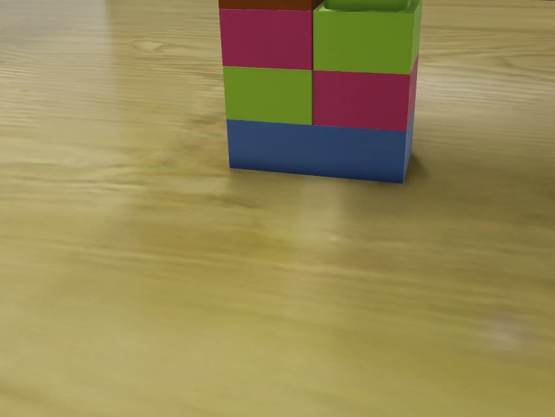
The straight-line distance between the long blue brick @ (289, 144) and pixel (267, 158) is 1 cm.
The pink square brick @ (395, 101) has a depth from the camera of 22 cm.
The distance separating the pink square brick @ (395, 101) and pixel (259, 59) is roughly 5 cm.
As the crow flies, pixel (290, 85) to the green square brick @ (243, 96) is 2 cm.
